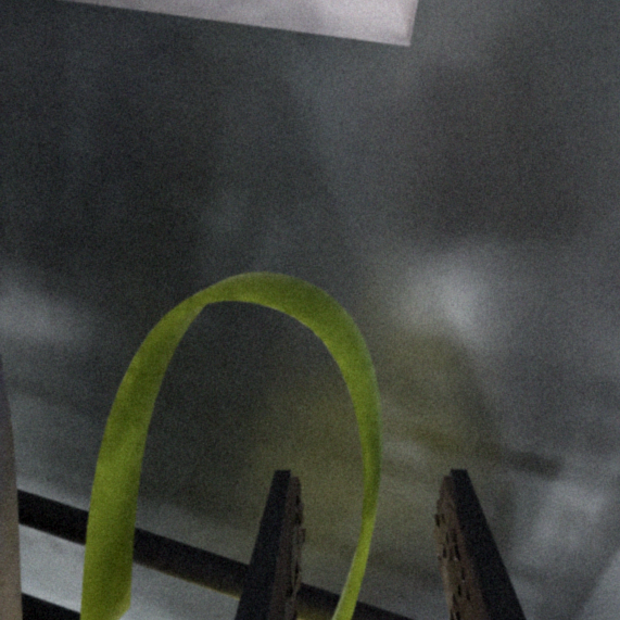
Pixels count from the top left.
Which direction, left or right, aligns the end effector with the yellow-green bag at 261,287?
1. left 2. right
1
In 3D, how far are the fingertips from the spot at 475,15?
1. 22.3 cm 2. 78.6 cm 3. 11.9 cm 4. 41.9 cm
1
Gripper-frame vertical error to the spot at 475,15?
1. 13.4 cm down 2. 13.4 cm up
2
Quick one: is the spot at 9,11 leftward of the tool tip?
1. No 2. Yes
2
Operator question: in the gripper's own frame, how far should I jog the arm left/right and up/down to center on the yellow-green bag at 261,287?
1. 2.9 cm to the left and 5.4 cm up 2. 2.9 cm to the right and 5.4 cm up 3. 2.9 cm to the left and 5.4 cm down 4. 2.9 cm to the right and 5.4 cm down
1
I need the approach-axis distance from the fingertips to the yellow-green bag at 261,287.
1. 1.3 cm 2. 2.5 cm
2
